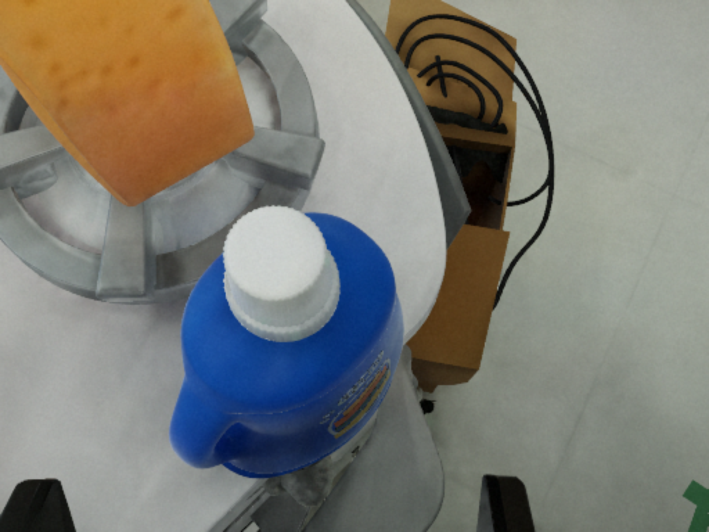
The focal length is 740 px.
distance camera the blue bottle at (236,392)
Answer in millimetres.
About 165 mm from the camera.
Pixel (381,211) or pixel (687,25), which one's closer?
Pixel (381,211) is the nearer one.
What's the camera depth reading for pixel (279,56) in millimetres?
The camera is 291 mm from pixel (279,56).
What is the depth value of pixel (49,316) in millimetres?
It's 269 mm away.
